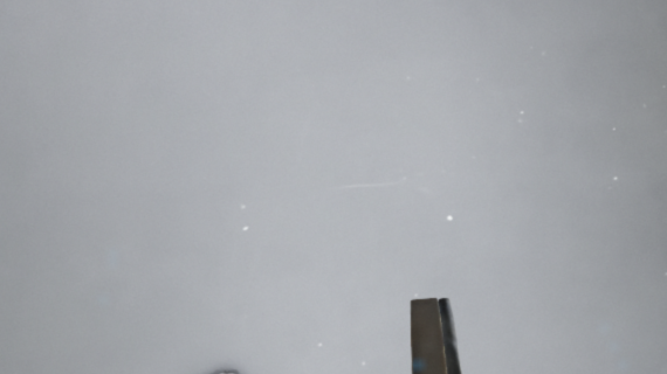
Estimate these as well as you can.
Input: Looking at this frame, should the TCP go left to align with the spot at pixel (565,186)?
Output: no
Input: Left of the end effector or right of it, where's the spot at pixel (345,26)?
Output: left
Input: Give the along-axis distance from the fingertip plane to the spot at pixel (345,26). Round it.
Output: 38 cm
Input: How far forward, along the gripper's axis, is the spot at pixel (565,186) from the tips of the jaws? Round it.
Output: 37 cm
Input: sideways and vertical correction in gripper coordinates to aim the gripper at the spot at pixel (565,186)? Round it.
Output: 8 cm to the right and 8 cm down
